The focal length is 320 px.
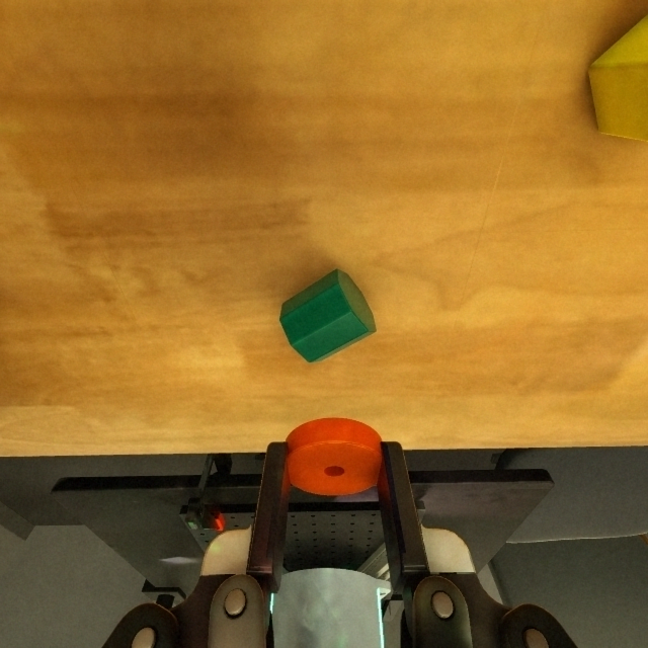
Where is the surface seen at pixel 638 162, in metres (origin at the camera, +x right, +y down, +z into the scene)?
(0.144, -0.074, 0.146)

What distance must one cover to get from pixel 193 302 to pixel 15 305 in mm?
108

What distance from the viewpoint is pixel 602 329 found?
206mm

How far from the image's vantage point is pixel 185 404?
25.1 centimetres

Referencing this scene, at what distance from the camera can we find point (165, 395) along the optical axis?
0.800 ft

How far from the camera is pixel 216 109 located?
134mm

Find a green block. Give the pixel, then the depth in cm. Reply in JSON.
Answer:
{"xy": [347, 314], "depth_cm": 15.2}

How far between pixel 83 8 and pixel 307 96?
0.084 m

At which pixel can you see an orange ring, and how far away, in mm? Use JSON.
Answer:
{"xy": [317, 446], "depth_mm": 103}

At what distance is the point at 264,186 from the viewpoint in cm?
15.3

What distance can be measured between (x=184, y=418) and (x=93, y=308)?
0.369 ft

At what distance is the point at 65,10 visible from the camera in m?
0.116

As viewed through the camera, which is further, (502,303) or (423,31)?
(502,303)

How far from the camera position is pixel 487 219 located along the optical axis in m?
0.162

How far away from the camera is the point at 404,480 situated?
0.098 meters

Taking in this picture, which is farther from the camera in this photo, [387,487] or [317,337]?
[317,337]

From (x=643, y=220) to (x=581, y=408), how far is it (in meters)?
0.157

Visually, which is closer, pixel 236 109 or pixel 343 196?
pixel 236 109

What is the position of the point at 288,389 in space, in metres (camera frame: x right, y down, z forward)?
(-0.027, 0.049, 0.240)
